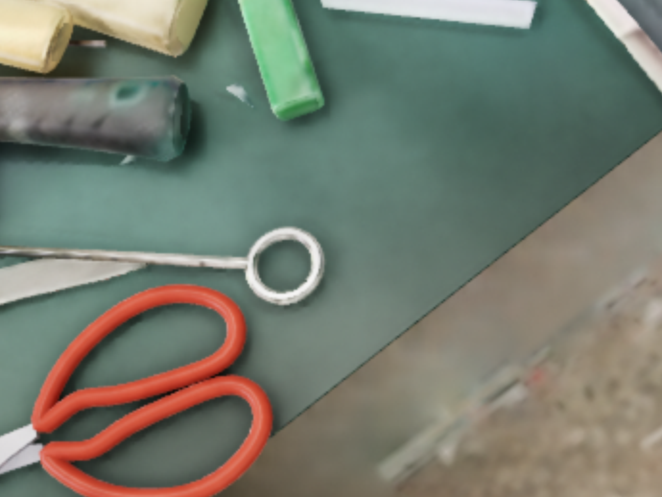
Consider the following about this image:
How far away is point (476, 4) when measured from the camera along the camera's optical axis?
0.423 meters

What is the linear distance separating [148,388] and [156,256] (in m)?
0.055

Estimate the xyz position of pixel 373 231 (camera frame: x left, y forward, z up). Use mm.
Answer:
(-18, 405, 7)

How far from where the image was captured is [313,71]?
0.416 meters

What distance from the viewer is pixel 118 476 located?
15.61 inches

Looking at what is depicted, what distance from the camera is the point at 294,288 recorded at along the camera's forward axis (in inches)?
15.68

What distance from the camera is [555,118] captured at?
0.404 meters

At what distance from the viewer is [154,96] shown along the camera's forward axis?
1.349 feet

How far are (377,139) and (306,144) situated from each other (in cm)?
3.1

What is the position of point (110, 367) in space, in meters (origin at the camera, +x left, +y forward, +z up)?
(0.090, 0.410, -0.049)

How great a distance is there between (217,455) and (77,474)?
5.5 cm

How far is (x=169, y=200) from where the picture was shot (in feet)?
1.398

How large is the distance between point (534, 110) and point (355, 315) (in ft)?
0.377

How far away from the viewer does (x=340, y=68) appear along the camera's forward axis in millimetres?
429

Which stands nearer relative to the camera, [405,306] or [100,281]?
[405,306]

